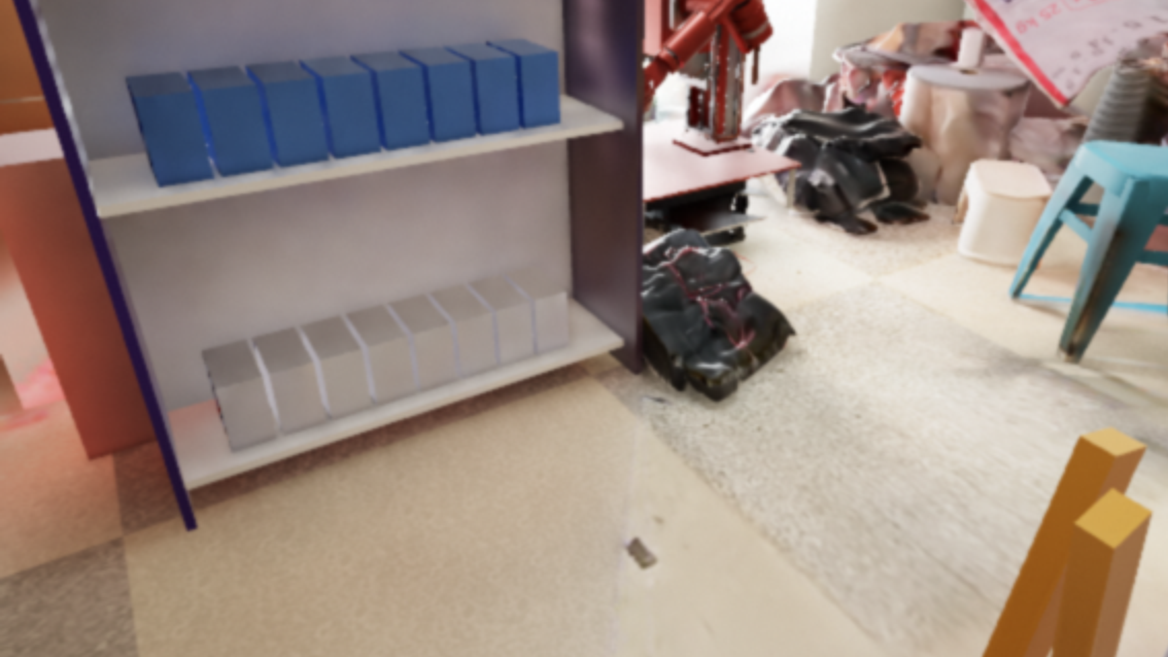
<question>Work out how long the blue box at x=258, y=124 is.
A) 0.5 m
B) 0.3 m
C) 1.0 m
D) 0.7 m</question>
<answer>D</answer>
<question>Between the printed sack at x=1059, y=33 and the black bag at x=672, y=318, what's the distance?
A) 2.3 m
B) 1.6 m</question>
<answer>B</answer>
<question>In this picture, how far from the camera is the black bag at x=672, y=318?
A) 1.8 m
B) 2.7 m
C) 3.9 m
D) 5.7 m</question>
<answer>A</answer>
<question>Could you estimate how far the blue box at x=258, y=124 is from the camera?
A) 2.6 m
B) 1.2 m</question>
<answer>B</answer>
